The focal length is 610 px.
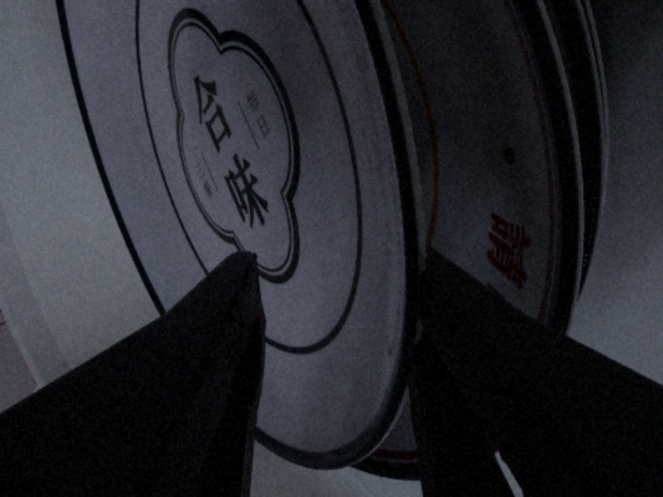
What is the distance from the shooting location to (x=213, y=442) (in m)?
0.09

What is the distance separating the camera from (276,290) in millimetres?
169

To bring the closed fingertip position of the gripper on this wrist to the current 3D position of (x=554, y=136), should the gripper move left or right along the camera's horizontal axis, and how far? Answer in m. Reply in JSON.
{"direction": "right", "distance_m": 0.033}

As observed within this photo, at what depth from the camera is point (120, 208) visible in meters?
0.23

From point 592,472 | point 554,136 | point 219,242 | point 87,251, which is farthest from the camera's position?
point 87,251

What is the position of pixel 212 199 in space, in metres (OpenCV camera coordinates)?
(-0.036, -0.015, 0.185)

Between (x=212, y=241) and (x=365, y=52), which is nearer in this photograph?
(x=365, y=52)

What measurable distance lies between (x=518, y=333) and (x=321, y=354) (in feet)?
0.30

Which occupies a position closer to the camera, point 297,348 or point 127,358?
point 127,358

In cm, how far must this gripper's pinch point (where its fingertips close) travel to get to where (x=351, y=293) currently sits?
2.6

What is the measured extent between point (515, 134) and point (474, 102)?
1.3 cm

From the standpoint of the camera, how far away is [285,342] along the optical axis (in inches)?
6.81

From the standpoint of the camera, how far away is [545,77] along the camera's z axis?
0.09 meters

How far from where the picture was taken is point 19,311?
312 mm

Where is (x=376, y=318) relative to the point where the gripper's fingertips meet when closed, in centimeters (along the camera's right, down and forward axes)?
(0.8, 0.9, 1.5)

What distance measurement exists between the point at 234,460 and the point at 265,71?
3.32 inches

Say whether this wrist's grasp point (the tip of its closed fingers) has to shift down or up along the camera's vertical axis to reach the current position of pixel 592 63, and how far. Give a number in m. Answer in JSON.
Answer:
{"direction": "up", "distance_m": 0.036}

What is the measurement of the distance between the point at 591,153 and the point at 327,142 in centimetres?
4.9

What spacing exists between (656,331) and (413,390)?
7.4cm

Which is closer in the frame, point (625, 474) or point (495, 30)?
point (625, 474)

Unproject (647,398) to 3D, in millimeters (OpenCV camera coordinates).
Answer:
(28, 13, 54)

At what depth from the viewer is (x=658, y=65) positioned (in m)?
0.12

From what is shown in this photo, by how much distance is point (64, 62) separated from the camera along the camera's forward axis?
265mm

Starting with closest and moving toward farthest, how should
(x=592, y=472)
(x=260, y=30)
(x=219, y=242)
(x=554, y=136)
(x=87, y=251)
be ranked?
(x=592, y=472) → (x=554, y=136) → (x=260, y=30) → (x=219, y=242) → (x=87, y=251)

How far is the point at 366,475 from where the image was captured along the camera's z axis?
0.27m

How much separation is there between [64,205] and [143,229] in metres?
0.10

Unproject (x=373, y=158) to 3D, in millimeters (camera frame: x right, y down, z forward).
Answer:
(7, -16, 108)
